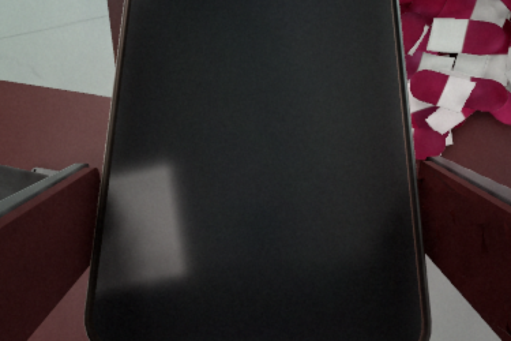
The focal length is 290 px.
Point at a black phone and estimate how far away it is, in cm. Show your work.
Position in the image: (199, 250)
Edges: (104, 155), (414, 155)
Size in pixels = 414 − 104 = 310 px
Actual size ≈ 7.8 cm
Distance from the camera = focal length × actual size / size in pixels = 290 × 7.8 / 310 = 7.3 cm
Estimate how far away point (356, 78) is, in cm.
7.8
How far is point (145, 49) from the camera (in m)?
0.08
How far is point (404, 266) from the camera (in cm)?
6.8
